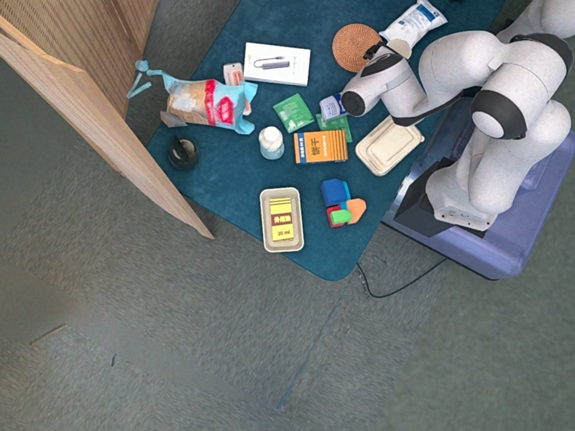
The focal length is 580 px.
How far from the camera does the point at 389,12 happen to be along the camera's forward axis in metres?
1.805

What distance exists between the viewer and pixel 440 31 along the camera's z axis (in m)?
1.802

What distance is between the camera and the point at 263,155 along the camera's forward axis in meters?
1.695

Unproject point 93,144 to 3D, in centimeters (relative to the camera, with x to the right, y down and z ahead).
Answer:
(-67.0, -24.5, 200.9)

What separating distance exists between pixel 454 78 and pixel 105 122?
0.650 meters

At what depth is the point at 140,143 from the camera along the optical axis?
104.1 cm

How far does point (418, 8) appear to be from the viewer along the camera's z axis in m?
1.776

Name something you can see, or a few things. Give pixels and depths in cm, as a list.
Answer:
- green sachet (291,117): 172.3 cm
- white box (275,59): 174.0 cm
- white plastic packet (414,19): 176.4 cm
- blue bread bag (188,105): 161.9 cm

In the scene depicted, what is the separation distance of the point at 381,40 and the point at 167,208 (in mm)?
959

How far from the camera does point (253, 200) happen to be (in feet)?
5.524

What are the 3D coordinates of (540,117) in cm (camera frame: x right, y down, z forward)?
(47.0, -18.2, 108.2)

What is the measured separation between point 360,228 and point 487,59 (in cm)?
71.3

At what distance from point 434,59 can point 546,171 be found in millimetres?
1176

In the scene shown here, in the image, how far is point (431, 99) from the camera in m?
1.259

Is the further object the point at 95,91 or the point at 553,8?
the point at 553,8

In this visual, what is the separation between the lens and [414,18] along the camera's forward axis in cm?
176.5

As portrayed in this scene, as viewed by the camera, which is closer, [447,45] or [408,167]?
[447,45]

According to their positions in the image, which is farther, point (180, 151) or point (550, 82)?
point (180, 151)
